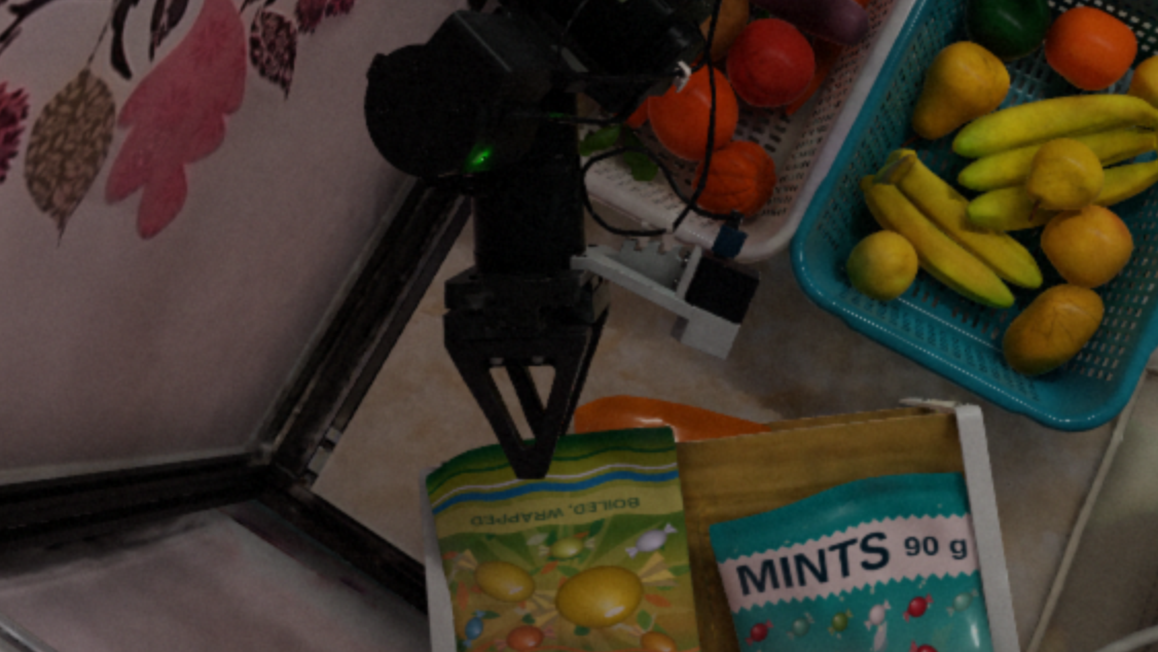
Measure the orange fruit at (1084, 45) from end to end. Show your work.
True size ≈ 6.7 cm
Edge pixels: (1053, 24), (1124, 72)
Apparent size = √((1124 - 1053)² + (72 - 24)²) = 86 px
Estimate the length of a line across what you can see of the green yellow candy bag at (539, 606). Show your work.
True size ≈ 12.5 cm
Edge pixels: (452, 619), (692, 584)
Apparent size = √((692 - 452)² + (619 - 584)²) = 243 px
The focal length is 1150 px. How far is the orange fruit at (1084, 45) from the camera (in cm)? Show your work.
Depth = focal length × true size / apparent size = 1150 × 6.7 / 86 = 89.6 cm
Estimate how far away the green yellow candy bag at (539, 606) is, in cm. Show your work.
Depth = focal length × true size / apparent size = 1150 × 12.5 / 243 = 59.2 cm
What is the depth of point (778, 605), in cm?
57.7
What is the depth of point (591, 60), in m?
0.574
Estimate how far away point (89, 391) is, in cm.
74.3
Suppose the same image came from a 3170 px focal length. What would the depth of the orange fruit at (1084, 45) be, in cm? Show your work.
Depth = focal length × true size / apparent size = 3170 × 6.7 / 86 = 247.0 cm
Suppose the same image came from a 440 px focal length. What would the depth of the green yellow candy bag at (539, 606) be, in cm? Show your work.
Depth = focal length × true size / apparent size = 440 × 12.5 / 243 = 22.6 cm
